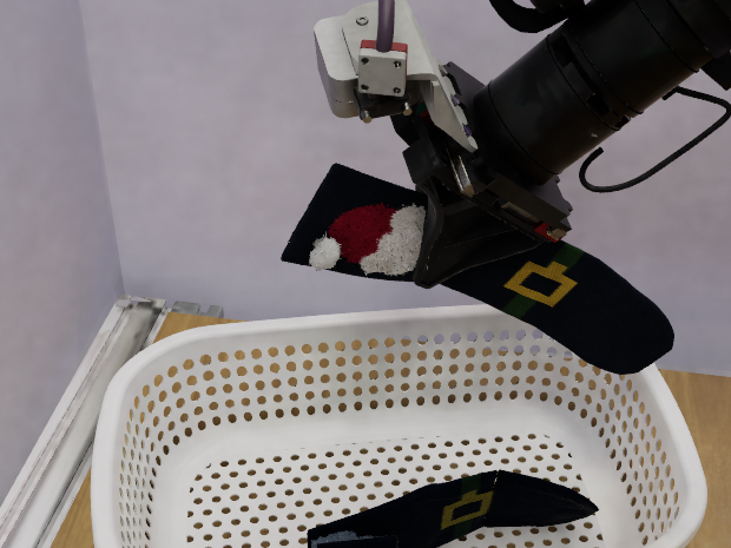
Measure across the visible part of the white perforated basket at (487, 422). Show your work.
True span: about 36.1 cm
Edges: (91, 503), (697, 455)
Apparent span = sqrt((697 - 91)^2 + (503 - 455)^2) = 608 px
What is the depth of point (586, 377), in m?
0.85
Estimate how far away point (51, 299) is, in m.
0.87
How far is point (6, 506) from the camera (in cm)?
82.2
